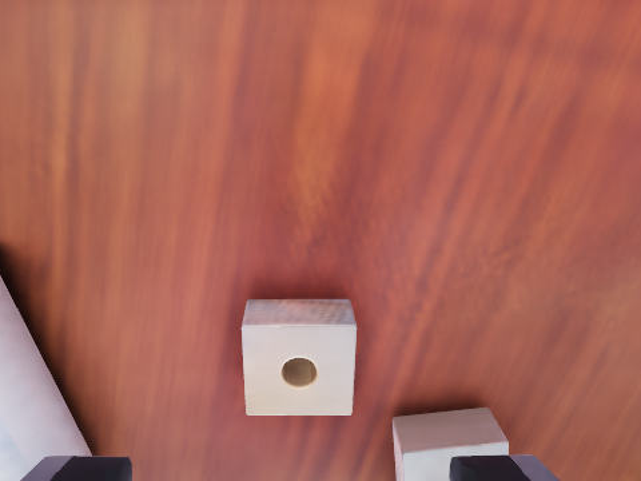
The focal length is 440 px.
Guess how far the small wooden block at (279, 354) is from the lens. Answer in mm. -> about 114 mm
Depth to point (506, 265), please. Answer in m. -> about 0.125 m
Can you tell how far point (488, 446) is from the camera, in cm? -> about 12.9 cm
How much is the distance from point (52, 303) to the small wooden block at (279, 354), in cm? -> about 6.7 cm
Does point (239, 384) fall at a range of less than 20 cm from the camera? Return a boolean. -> true
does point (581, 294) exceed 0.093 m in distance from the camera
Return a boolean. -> true
